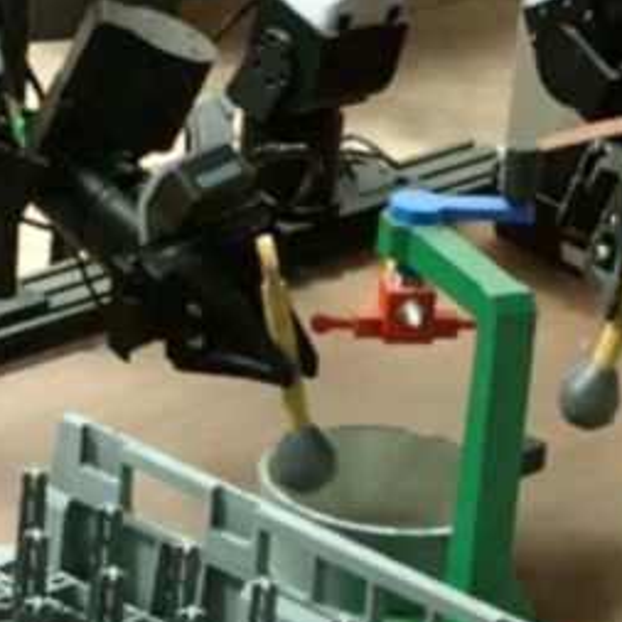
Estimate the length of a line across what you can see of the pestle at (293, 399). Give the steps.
True size ≈ 14.3 cm
Opposite edges: (261, 239), (312, 494)
Size in the image = √((312 - 261)² + (494 - 239)²) = 260 px
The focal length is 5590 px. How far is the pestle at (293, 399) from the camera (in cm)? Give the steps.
Depth = focal length × true size / size in the image = 5590 × 14.3 / 260 = 307.4 cm
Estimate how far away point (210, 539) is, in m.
2.84
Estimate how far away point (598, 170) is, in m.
3.00
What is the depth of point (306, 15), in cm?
328.5
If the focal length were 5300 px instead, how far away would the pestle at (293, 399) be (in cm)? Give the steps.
Depth = focal length × true size / size in the image = 5300 × 14.3 / 260 = 291.5 cm
